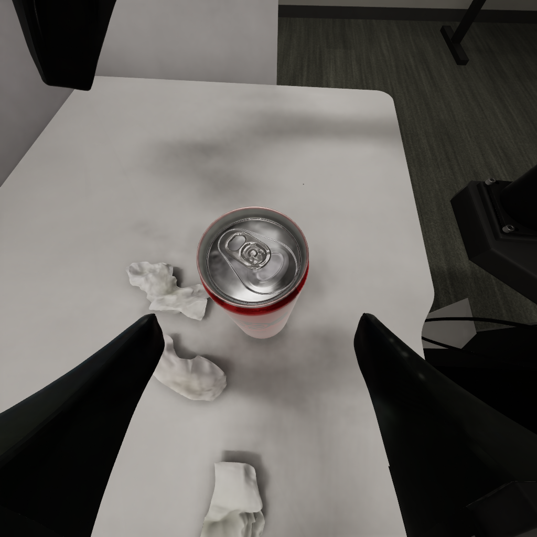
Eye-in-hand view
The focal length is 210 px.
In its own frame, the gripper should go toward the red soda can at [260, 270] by 0.1 inches to the right and 1.2 inches up.
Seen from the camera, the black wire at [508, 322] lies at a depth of 11.3 inches.
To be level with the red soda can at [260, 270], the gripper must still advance 0.3 inches.
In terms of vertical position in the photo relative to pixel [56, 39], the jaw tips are further down.
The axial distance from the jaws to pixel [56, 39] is 2.4 inches.
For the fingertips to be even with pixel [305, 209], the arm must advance 8.4 inches.
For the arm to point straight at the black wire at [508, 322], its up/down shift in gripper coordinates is 5.0 inches down.
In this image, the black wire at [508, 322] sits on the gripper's right.
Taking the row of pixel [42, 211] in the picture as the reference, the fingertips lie below it.
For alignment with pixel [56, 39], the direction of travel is left.
